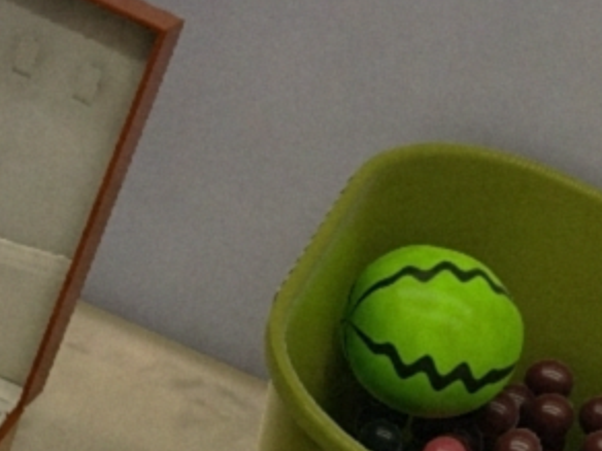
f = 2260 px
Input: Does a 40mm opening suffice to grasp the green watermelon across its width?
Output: No
